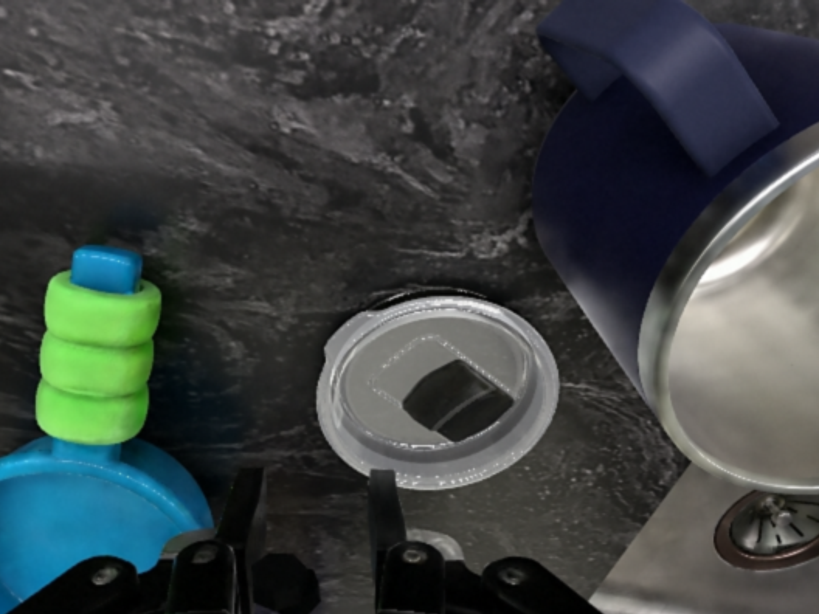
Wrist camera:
[request] Is the clear lid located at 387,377 rightward of where the gripper currently is? (yes/no)
[reply] yes
[request] Align with point 185,79: left or right?
[reply] left
[request] What translation, sideways and vertical only, points the jaws at point 135,281?
[reply] left by 6.0 centimetres and up by 5.3 centimetres
[request] Based on the hand-eye camera, up or down to aim at the clear lid?
[reply] up
[request] In tool terms, how much left/right and up/down until the tool tip points at point 275,281?
[reply] left by 1.7 centimetres and up by 4.9 centimetres
[request] Along the gripper's pointing direction, would the clear lid lie beyond a 3.4 centimetres advance? (yes/no)
[reply] yes
